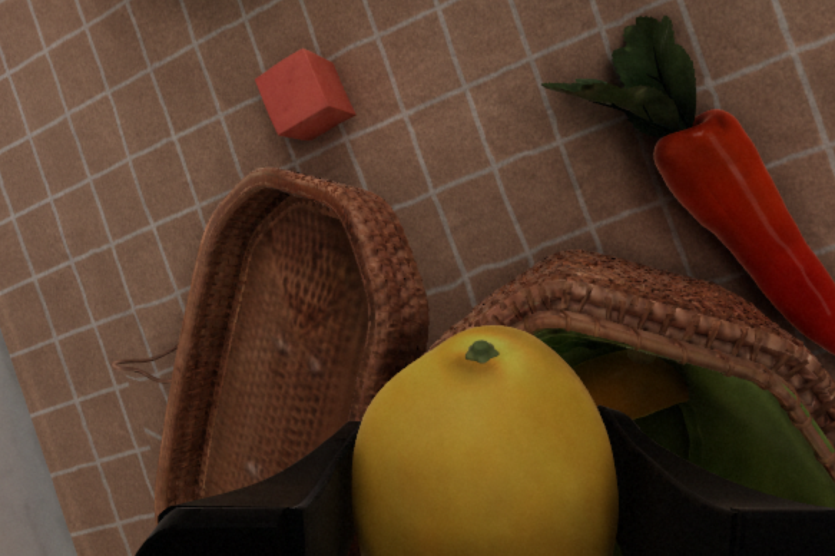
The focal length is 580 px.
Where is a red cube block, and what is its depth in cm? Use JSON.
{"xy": [305, 112], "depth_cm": 31.7}
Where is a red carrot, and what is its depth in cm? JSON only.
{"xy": [691, 169], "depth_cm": 26.3}
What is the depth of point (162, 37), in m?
0.379
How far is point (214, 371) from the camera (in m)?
0.377
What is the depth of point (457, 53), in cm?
32.5
